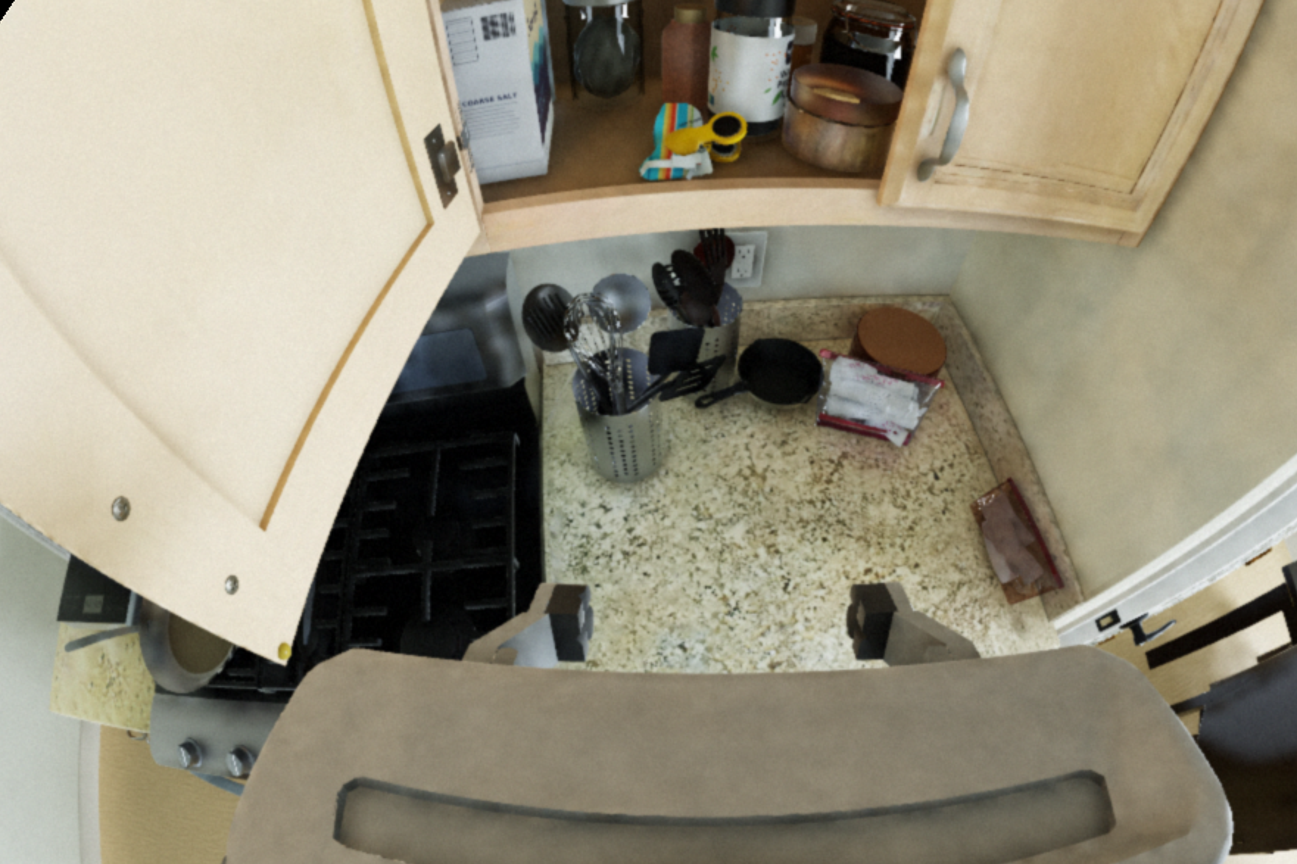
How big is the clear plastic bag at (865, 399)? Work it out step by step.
True span ≈ 18.0 cm
Opposite edges: (818, 387), (924, 414)
Span in the image = sqrt((924 - 818)^2 + (414 - 387)^2) = 109 px
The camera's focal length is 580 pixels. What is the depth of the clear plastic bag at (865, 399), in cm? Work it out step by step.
Depth = focal length * true span / span in the image = 580 * 18.0 / 109 = 95.8 cm
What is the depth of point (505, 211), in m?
0.417
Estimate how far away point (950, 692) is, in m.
0.107
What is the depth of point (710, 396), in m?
0.929
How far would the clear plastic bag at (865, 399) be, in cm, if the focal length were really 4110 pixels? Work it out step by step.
Depth = focal length * true span / span in the image = 4110 * 18.0 / 109 = 678.7 cm
